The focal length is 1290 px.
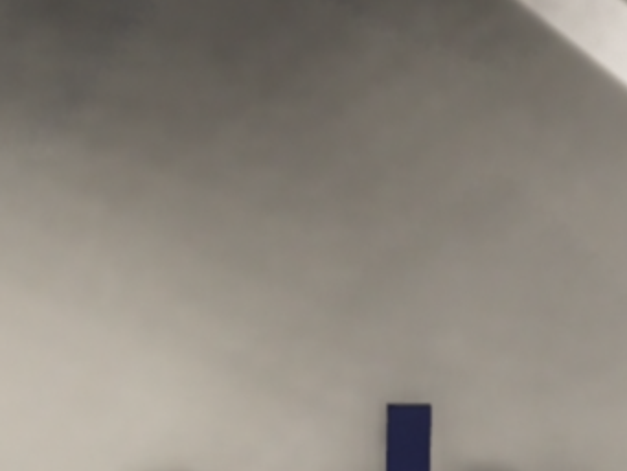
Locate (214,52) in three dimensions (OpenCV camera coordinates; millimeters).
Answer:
(-10, -19, 134)

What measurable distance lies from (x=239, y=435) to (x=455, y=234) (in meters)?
0.03

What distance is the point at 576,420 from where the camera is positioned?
0.14m

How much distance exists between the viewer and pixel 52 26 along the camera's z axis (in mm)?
134

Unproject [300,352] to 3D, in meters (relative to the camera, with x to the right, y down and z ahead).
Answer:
(-0.001, 0.012, 0.136)

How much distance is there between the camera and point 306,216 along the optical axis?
0.14 metres

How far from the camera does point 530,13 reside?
0.13 metres

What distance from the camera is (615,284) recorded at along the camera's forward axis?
13.4cm

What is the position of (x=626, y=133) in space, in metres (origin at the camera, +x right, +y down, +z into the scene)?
(0.032, -0.011, 0.134)

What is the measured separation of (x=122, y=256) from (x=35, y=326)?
0.46 inches

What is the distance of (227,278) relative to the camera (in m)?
0.14

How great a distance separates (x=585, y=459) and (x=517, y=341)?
1.5cm

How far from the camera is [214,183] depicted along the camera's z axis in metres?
0.14

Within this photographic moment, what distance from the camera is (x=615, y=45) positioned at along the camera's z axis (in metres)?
0.13

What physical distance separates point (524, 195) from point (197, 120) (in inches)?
1.37

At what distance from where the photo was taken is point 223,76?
0.440 feet

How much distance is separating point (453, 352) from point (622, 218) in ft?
0.07
